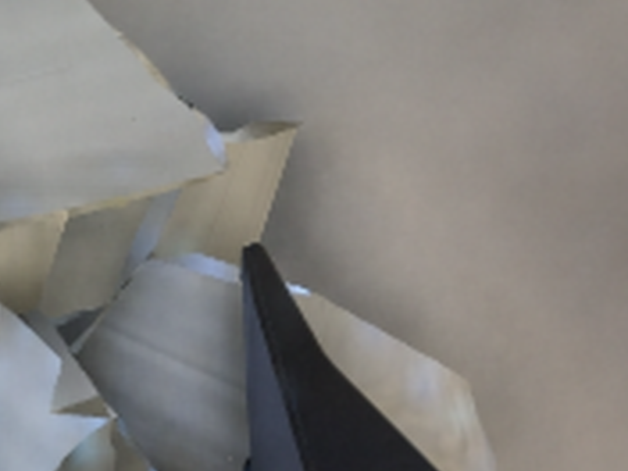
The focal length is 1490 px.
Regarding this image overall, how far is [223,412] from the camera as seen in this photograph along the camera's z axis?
200 mm

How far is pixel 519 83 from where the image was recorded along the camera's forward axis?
0.227m

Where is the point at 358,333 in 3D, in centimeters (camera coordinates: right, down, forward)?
(0.6, 1.4, 21.4)

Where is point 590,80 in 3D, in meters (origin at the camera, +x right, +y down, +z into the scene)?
(0.040, -0.023, 0.223)

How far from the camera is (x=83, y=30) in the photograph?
174 millimetres

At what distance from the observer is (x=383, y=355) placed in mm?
216

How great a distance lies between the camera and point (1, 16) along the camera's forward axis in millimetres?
174

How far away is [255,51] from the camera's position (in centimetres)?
23.8

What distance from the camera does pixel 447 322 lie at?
247mm

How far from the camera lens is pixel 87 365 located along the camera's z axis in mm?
208

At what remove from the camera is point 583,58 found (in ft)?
0.729
